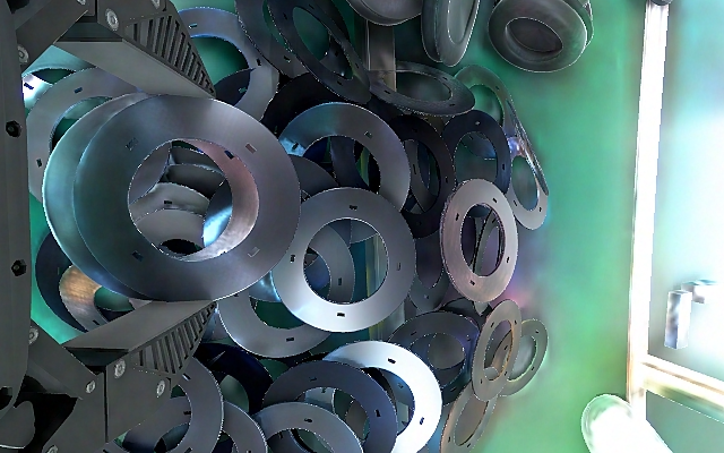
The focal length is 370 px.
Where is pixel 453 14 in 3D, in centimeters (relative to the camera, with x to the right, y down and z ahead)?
(7.7, -17.8, 31.2)

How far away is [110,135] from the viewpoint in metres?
0.163

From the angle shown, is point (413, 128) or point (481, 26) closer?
point (413, 128)

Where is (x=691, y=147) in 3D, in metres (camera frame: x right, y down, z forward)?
(0.498, -0.119, 0.560)

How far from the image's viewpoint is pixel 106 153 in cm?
16.3

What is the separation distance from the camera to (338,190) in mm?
239

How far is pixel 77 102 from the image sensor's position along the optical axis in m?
0.234

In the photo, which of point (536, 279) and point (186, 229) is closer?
point (186, 229)

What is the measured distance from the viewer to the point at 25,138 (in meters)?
0.067

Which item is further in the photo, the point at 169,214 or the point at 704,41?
the point at 704,41

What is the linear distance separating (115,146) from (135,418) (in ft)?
0.368

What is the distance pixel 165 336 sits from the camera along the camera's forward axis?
5.57 inches

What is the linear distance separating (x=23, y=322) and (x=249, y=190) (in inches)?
4.77

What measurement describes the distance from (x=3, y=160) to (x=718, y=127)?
2.722ft

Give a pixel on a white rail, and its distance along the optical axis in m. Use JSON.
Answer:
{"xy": [646, 139], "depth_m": 0.503}

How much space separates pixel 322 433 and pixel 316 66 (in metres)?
0.244

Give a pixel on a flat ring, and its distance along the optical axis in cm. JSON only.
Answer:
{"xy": [111, 224], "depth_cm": 16.5}

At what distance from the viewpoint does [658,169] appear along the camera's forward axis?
53.0 cm

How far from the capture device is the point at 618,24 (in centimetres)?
46.6
